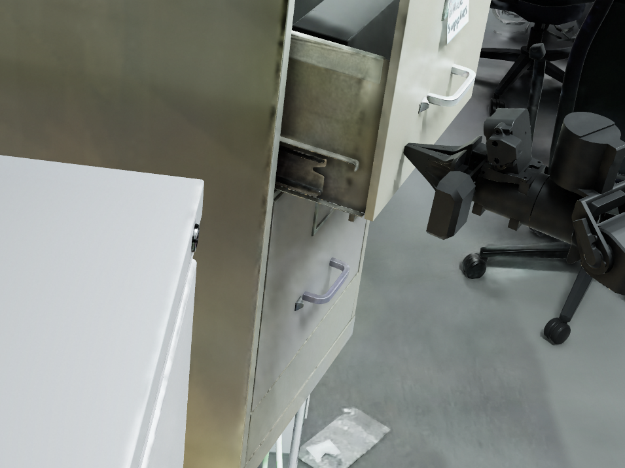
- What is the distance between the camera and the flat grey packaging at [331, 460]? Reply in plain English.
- It's roughly 288 centimetres from the lens.
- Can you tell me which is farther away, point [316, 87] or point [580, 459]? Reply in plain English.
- It would be point [580, 459].
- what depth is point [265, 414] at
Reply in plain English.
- That's 154 centimetres.
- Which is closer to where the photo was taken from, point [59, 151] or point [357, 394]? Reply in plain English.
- Point [59, 151] is the nearer one.
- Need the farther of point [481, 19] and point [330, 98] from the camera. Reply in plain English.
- Probably point [481, 19].
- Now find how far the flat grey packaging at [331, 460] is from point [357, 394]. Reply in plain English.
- ~26 centimetres
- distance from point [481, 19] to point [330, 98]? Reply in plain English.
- That's roughly 31 centimetres.
